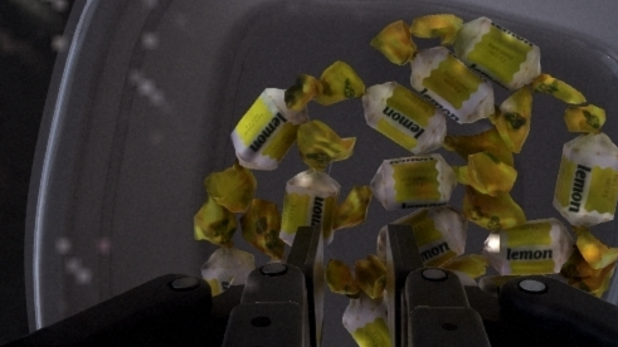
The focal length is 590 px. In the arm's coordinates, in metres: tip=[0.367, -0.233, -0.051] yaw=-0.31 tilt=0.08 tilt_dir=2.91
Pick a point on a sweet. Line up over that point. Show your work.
Sweet: at (300, 203)
Going straight down, the gripper lands at: (357, 237)
Error right in the image ≈ -0.016 m
Error up in the image ≈ 0.015 m
Image right, in the arm's axes = (cos(yaw), sin(yaw)) = (cos(-0.31), sin(-0.31)) = (0.952, -0.305)
Image up, in the arm's axes = (-sin(yaw), cos(yaw)) = (0.305, 0.952)
Move = error right × image right + error up × image up = -0.016 × (0.952, -0.305) + 0.015 × (0.305, 0.952) = (-0.011, 0.019) m
Target = tip + move = (0.367, -0.233) + (-0.011, 0.019) = (0.356, -0.214) m
Length of the move = √((-0.011)² + 0.019²) = 0.022 m
Lined up before moving (within 0.02 m)? 0.022 ≥ 0.02, so no
